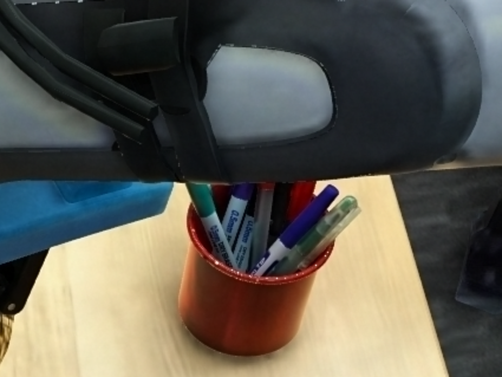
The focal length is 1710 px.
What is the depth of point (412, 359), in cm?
109.3
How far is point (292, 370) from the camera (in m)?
1.08
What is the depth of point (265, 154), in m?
0.49
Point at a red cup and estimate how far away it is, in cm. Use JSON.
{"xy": [240, 312], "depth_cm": 104.5}
